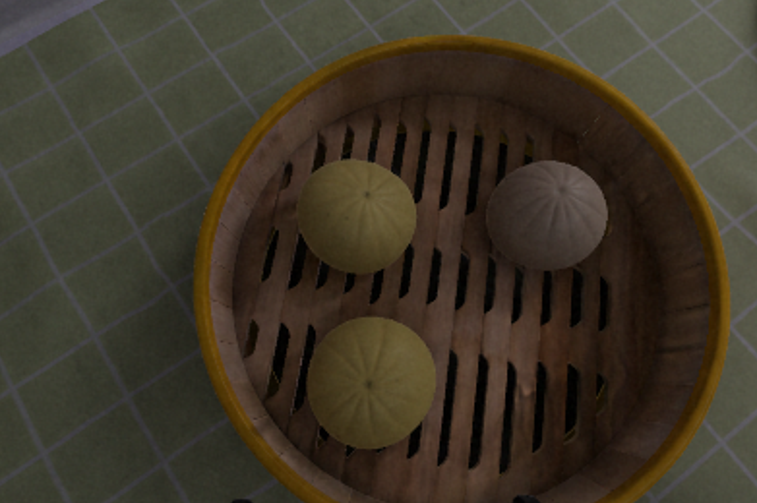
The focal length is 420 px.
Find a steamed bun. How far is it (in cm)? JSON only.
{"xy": [556, 196], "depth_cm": 17.8}
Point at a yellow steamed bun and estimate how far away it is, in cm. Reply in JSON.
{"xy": [361, 356], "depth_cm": 16.6}
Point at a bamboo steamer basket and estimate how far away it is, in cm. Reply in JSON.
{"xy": [380, 84], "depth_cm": 21.8}
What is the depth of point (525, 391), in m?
0.196
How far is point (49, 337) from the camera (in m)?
0.228
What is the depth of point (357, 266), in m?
0.183
